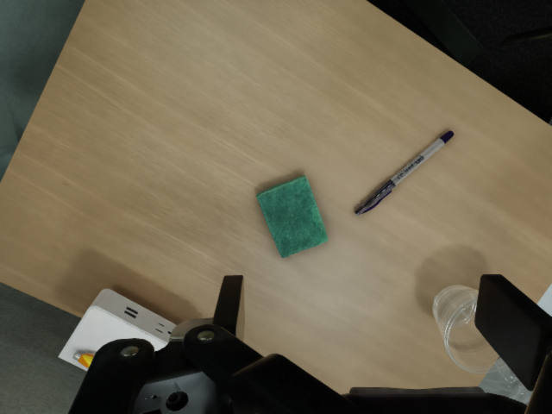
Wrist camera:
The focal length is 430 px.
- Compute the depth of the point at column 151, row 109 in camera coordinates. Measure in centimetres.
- 47.1 cm.
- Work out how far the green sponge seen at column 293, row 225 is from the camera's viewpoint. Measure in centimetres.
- 49.6 cm.
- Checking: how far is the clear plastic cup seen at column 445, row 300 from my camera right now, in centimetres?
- 51.9 cm.
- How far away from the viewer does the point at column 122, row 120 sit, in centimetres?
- 47.1 cm.
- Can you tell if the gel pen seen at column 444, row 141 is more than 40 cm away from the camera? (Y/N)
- Y.
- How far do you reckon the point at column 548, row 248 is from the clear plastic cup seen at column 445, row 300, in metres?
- 0.159 m.
